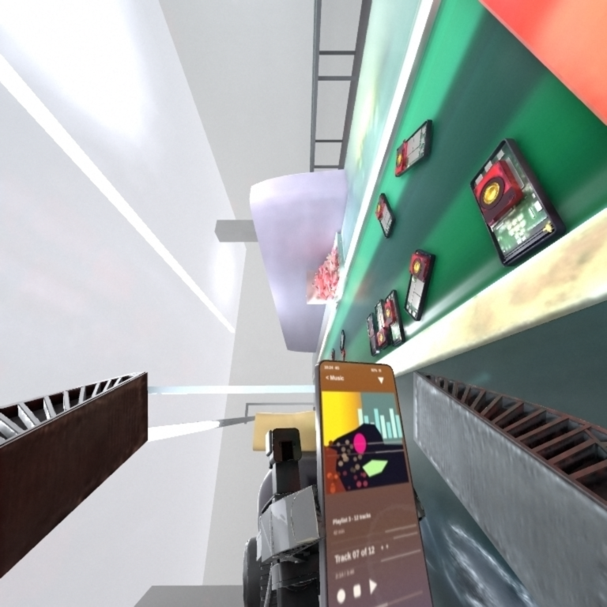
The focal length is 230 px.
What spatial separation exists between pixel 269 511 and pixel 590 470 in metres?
0.197

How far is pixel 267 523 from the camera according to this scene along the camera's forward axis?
6.61 inches

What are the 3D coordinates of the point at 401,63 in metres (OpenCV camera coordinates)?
(0.183, -0.450, 0.425)

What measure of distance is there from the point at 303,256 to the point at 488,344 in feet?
3.596

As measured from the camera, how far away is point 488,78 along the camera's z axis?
0.237 m

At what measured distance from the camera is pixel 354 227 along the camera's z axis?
0.813m

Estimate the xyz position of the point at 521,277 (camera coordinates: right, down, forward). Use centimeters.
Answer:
(18.4, -2.2, 19.2)

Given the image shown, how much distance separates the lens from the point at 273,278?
1.505m

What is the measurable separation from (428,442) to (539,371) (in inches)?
6.95

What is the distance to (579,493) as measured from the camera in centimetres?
3.4

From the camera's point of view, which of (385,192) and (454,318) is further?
(385,192)

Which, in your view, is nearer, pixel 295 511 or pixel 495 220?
pixel 295 511

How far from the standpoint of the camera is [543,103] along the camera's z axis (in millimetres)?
183

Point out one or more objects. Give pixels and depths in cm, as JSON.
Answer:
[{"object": "opened electronic case", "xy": [405, 153], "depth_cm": 40.9}, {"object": "smartphone", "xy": [367, 438], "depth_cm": 17.3}]

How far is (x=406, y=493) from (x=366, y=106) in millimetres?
872

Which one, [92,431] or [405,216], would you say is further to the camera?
[405,216]

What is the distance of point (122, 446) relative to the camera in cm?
7.3

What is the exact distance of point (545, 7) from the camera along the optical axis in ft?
0.520
